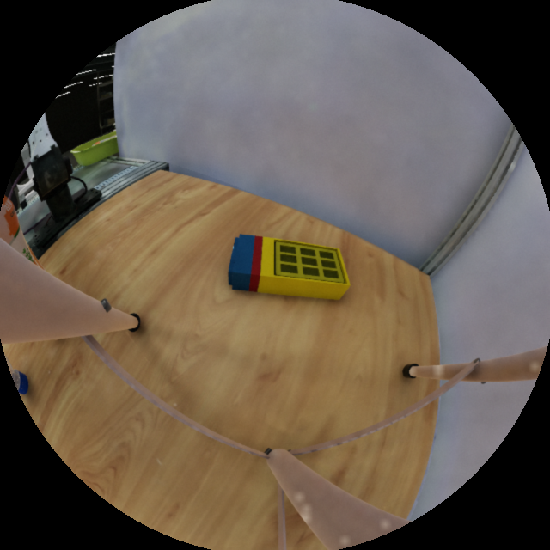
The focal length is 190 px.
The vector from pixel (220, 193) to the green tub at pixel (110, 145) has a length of 25.8 inches.
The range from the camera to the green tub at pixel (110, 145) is 17.7 inches.
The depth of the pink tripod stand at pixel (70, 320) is 0.8 inches.
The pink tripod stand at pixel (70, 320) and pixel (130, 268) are 9.8 inches apart.
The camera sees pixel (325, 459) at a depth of 4.8 inches.
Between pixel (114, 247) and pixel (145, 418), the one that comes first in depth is pixel (145, 418).
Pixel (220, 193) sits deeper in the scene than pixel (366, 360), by 6.4 inches.
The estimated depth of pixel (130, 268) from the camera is 8.4 inches.
